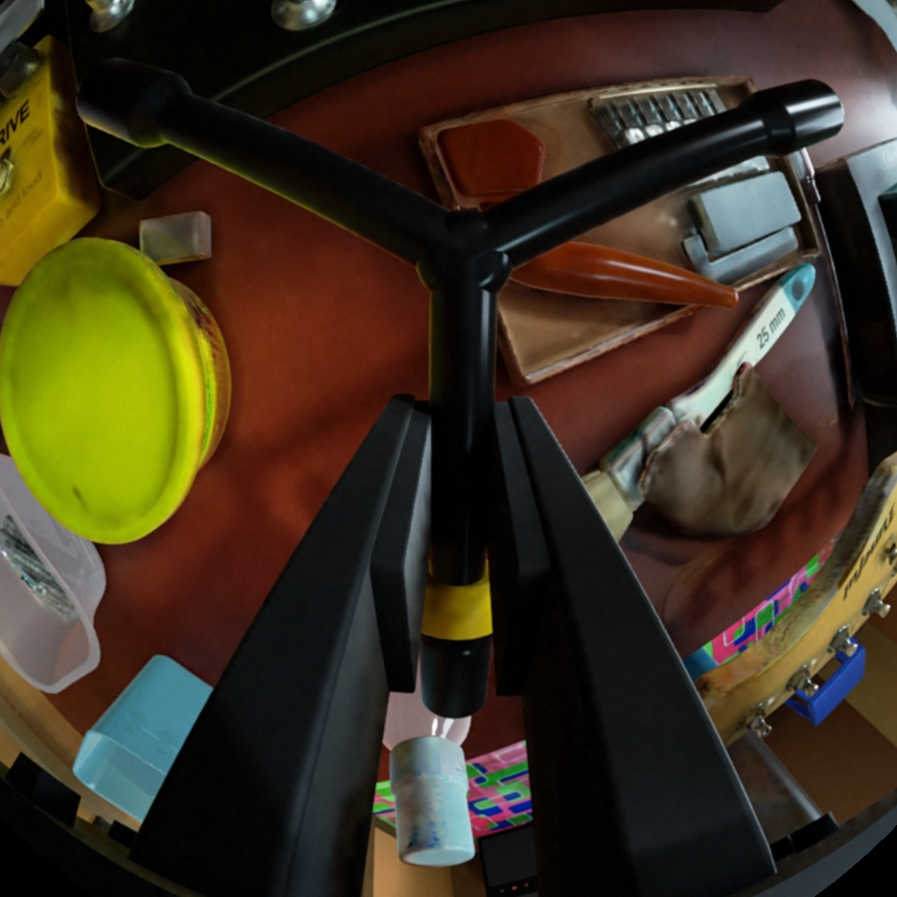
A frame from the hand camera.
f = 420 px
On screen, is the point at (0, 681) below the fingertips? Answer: yes
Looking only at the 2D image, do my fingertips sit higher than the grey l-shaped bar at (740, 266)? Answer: no
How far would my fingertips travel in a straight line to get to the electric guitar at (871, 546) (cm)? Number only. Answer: 17.2
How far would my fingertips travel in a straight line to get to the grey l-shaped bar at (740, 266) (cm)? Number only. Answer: 14.8
